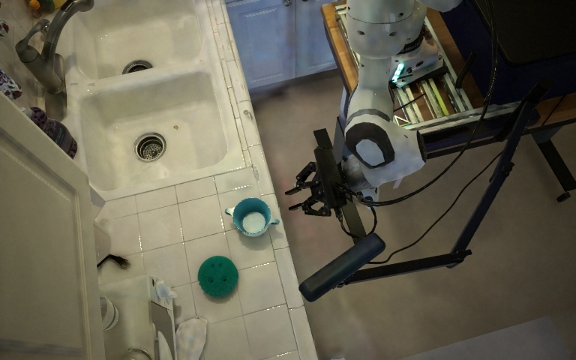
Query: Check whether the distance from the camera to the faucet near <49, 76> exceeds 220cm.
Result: no
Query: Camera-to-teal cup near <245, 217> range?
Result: 123cm
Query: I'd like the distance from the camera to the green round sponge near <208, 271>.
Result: 114cm
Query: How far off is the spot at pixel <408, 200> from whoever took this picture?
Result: 221cm
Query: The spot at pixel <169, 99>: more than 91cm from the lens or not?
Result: yes
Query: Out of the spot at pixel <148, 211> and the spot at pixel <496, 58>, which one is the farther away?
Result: the spot at pixel <148, 211>
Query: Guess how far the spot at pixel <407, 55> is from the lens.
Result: 122cm
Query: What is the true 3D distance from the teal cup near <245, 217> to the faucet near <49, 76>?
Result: 72cm
